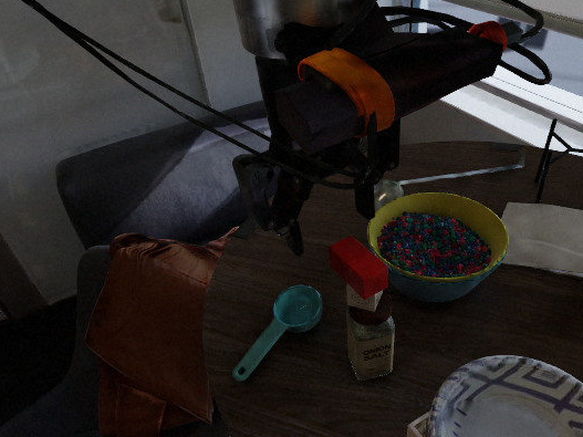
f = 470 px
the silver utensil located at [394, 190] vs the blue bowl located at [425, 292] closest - the blue bowl
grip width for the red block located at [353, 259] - 0.039 metres
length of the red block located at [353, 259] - 0.065 metres
